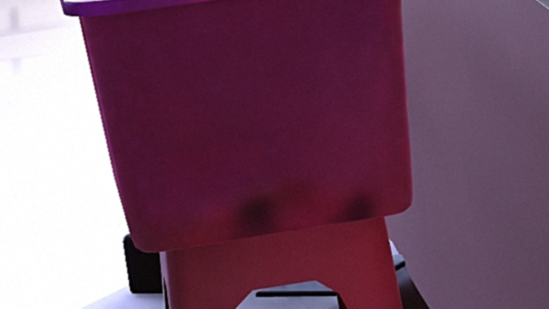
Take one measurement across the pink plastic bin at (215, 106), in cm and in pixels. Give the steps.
True size ≈ 35.2 cm
Edge pixels: (98, 104), (404, 56)
Apparent size = √((404 − 98)² + (104 − 56)²) = 310 px
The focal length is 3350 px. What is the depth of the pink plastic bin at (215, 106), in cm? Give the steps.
Depth = focal length × true size / apparent size = 3350 × 35.2 / 310 = 380.4 cm
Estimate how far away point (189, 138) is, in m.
3.794
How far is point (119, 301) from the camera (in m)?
4.636
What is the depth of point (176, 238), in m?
3.812
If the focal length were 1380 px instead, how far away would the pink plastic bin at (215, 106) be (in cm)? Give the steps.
Depth = focal length × true size / apparent size = 1380 × 35.2 / 310 = 156.7 cm
